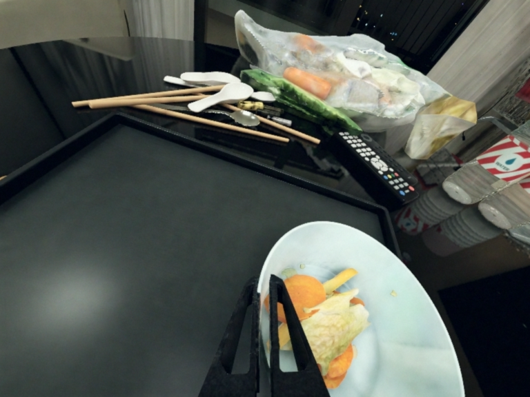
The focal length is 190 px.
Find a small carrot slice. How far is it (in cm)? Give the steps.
Position in the image: (335, 364)
Opposite edges: (327, 376), (353, 352)
Size in the image = √((353 - 327)² + (376 - 352)²) = 35 px
True size ≈ 2.2 cm
Distance = focal length · true size / size in the image = 190 · 2.2 / 35 = 11.9 cm
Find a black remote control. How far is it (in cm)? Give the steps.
Position in the image: (388, 177)
Opposite edges: (338, 131), (409, 202)
Size in the image = √((409 - 338)² + (202 - 131)²) = 100 px
True size ≈ 16.2 cm
Distance = focal length · true size / size in the image = 190 · 16.2 / 100 = 30.8 cm
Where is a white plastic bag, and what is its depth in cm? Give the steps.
Position in the image: (394, 96)
Opposite edges: (237, 12), (416, 111)
Size in the image = √((416 - 237)² + (111 - 12)²) = 205 px
True size ≈ 40.1 cm
Distance = focal length · true size / size in the image = 190 · 40.1 / 205 = 37.2 cm
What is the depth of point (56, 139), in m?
0.200
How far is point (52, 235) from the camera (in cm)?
14.1
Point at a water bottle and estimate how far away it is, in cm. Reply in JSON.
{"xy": [480, 184], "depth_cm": 31.5}
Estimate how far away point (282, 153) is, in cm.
29.5
